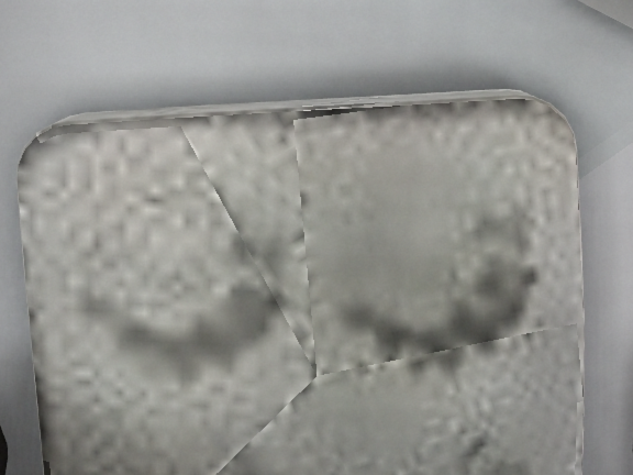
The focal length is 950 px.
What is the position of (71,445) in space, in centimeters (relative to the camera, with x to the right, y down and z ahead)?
(-3.5, 3.0, 13.8)

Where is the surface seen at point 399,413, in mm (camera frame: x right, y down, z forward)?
(12, 25, 137)

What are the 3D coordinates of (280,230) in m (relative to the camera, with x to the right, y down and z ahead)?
(-0.005, -0.001, 0.130)

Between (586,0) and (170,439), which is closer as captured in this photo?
(586,0)

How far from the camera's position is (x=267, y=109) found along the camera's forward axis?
0.13m

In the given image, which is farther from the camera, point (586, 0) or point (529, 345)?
point (529, 345)

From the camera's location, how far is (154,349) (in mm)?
134

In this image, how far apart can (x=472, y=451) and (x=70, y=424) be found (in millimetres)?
58

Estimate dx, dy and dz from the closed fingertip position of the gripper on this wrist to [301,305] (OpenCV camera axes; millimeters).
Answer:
(-2, -15, 1)

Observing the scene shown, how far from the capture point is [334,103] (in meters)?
0.13

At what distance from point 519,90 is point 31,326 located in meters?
0.08

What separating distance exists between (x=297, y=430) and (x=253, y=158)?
0.132 ft

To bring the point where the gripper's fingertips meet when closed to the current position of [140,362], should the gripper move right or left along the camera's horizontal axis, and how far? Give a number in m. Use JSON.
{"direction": "left", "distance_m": 0.025}

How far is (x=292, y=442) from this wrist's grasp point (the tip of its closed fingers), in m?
0.009

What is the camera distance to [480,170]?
128mm

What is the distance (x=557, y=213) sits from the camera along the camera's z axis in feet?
0.42

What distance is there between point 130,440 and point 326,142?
0.05 m

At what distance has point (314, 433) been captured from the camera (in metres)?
0.14

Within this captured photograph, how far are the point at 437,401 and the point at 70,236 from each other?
56 millimetres

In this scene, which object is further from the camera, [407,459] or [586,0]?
[407,459]

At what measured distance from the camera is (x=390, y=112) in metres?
0.13

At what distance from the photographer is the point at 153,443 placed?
13.8 cm

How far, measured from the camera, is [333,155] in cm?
12.7

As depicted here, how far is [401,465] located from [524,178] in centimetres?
4.6
